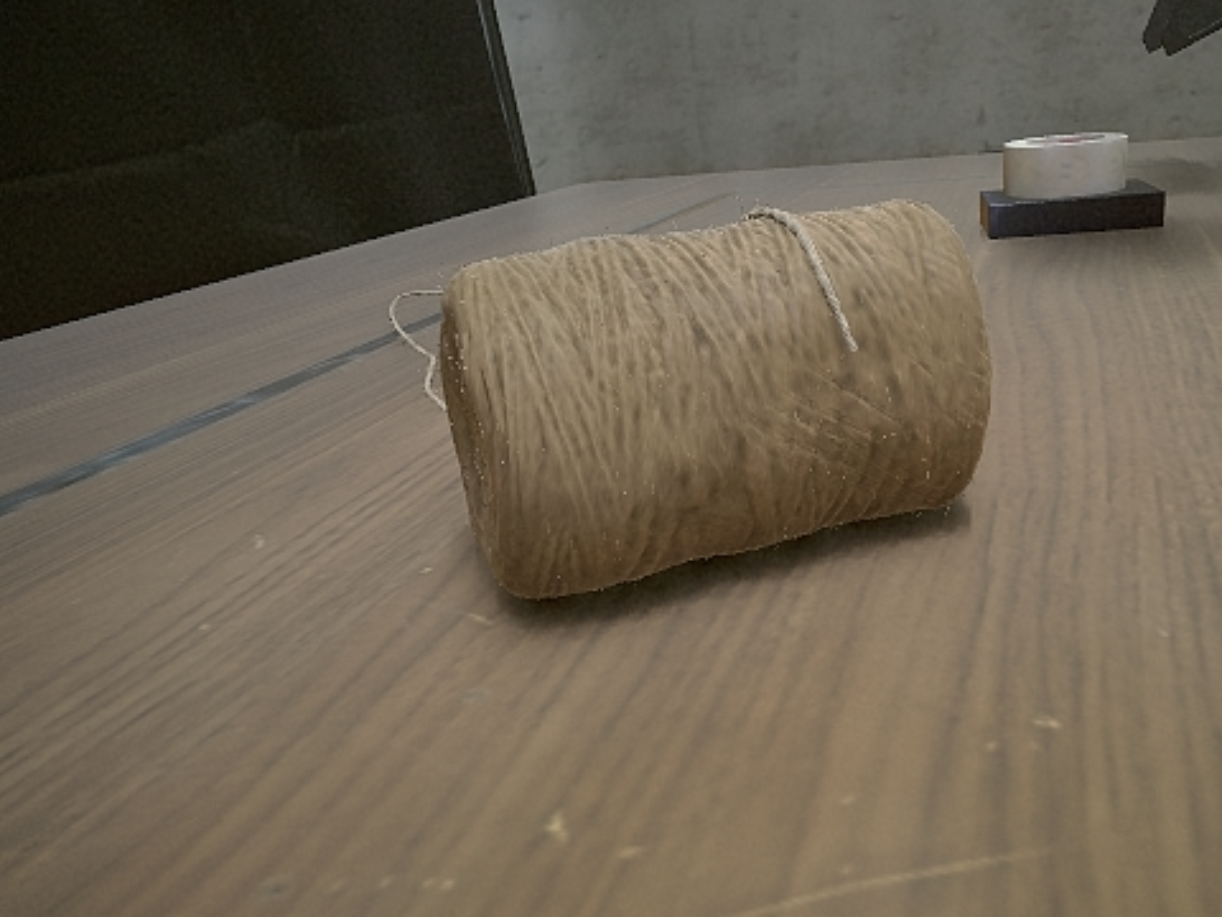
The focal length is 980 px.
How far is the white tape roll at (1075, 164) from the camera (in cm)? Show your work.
Actual size ≈ 6.4 cm
Edges: (1003, 165), (1124, 165)
Apparent size = 1124 − 1003 = 121 px
Distance = focal length × actual size ÷ apparent size = 980 × 6.4 ÷ 121 = 51.8 cm
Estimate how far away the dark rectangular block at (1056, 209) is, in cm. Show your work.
Actual size ≈ 9.7 cm
Edges: (980, 215), (1165, 201)
Apparent size = √((1165 − 980)² + (215 − 201)²) = 186 px
Distance = focal length × actual size ÷ apparent size = 980 × 9.7 ÷ 186 = 51.1 cm
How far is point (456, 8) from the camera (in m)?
1.012
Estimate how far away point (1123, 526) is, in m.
0.207
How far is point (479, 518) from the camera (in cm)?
20.4
